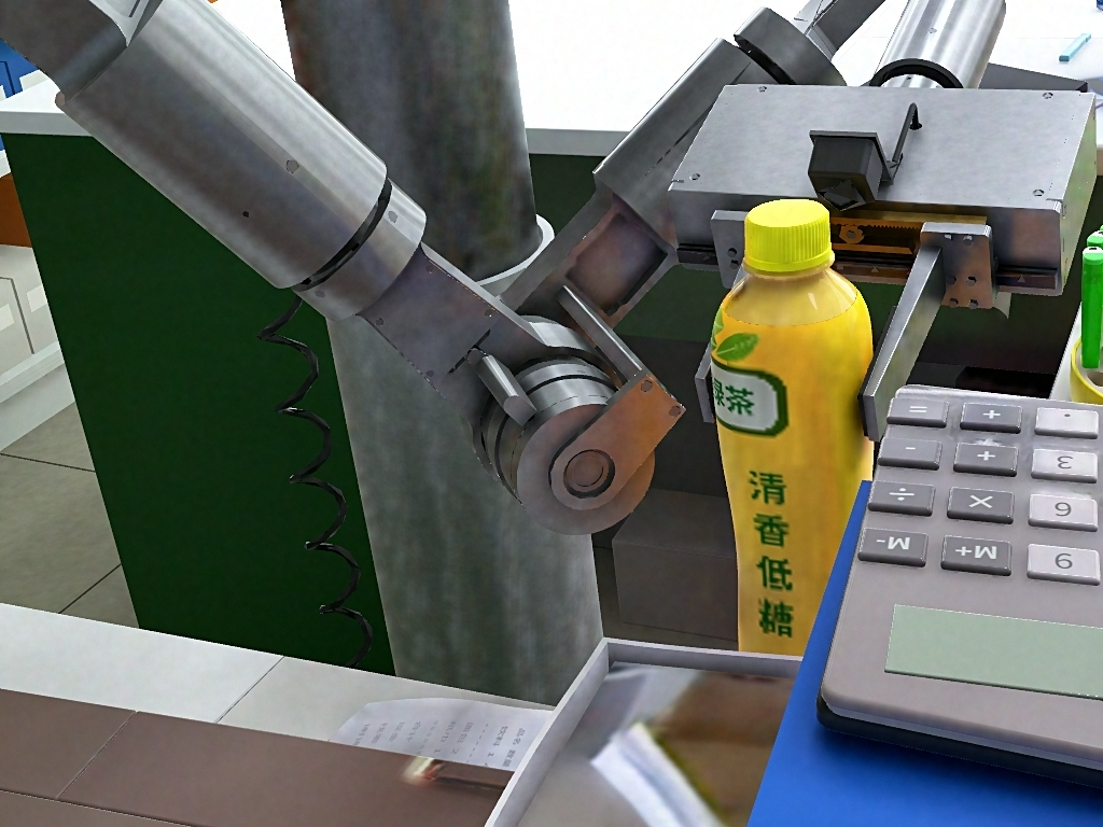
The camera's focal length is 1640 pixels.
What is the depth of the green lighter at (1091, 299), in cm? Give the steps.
Actual span ≈ 7.0 cm
Edges: (1090, 368), (1092, 246)
Span in pixels = √((1092 − 1090)² + (368 − 246)²) = 122 px
Distance = focal length × actual span ÷ span in pixels = 1640 × 7.0 ÷ 122 = 94.1 cm
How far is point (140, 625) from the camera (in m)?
2.13
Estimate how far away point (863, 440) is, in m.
0.62
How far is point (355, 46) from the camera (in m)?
0.96
